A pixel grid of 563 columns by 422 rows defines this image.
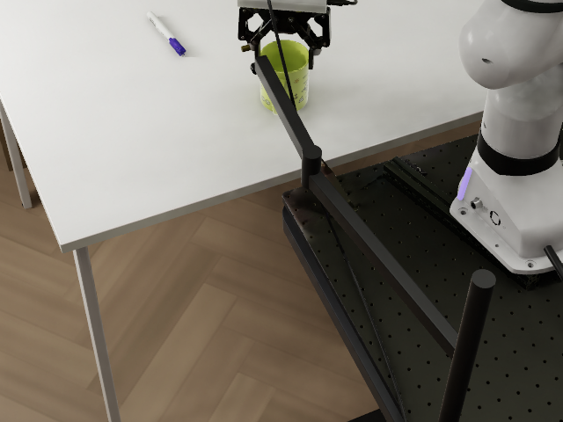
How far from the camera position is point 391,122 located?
74.07 inches

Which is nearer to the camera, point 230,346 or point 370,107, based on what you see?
point 370,107

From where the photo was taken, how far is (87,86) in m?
1.932

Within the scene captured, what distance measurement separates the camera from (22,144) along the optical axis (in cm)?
183.6

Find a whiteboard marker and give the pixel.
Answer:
(153,18)

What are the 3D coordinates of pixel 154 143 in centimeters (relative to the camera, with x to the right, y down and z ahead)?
(-21.4, -11.3, 184.1)

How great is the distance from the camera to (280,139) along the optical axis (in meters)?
1.852

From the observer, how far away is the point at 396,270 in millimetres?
1332

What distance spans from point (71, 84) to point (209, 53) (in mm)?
256

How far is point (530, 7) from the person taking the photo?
1.331 metres

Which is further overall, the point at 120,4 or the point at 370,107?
the point at 120,4

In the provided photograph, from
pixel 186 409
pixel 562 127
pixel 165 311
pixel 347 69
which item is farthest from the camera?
pixel 165 311

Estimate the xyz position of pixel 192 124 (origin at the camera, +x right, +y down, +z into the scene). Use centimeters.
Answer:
(-15.3, -14.8, 187.3)

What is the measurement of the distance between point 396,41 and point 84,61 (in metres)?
0.572

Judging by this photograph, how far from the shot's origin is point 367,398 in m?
2.352

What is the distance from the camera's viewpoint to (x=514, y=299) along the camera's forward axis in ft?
5.209

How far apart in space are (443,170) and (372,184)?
0.120m

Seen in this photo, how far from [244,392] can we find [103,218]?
0.761 metres
